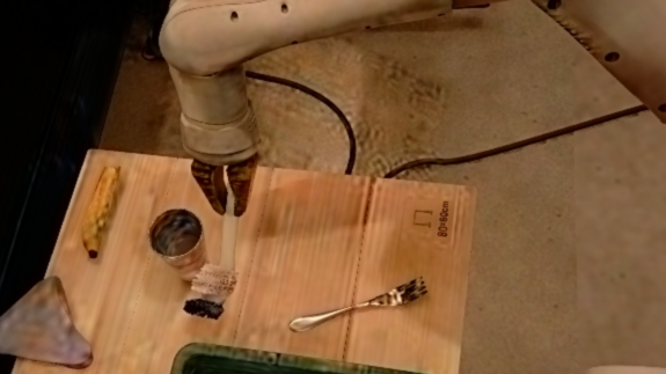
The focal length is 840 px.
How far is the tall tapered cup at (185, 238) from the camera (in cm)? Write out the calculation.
True size ≈ 7.1 cm
Opposite edges: (163, 261), (202, 223)
Apparent size = √((202 - 163)² + (261 - 223)²) = 54 px
Distance from the camera = focal length × true size / apparent size = 840 × 7.1 / 54 = 110.4 cm
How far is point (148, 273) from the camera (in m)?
1.196
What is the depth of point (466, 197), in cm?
119.5
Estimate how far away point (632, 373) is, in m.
1.220
